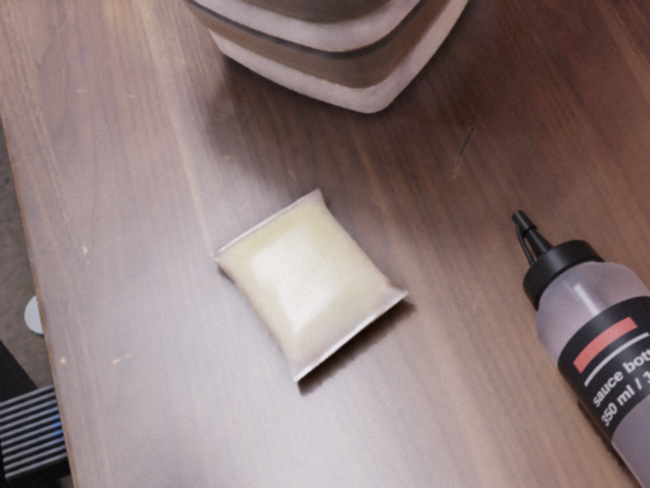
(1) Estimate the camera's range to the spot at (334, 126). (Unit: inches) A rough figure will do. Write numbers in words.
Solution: thirty-six inches
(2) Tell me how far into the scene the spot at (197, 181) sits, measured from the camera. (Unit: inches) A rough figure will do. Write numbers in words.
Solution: thirty-six inches
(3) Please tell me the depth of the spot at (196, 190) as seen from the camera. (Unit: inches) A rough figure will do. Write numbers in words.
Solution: thirty-six inches
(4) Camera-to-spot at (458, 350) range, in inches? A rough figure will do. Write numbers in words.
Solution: thirty-two inches
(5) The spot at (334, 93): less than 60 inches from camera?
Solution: yes
